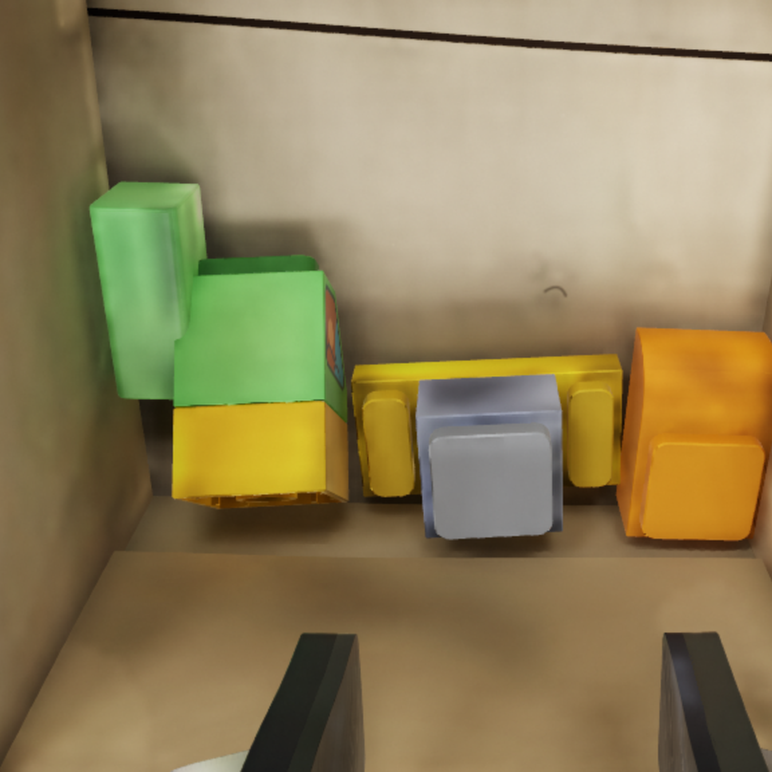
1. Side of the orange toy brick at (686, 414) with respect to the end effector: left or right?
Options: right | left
right
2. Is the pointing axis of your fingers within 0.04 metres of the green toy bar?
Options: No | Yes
No
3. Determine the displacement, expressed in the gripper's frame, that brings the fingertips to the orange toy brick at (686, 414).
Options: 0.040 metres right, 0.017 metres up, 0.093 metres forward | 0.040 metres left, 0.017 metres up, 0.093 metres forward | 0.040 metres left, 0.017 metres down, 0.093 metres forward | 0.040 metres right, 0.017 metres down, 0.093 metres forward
0.040 metres right, 0.017 metres up, 0.093 metres forward
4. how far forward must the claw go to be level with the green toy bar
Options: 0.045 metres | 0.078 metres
0.078 metres
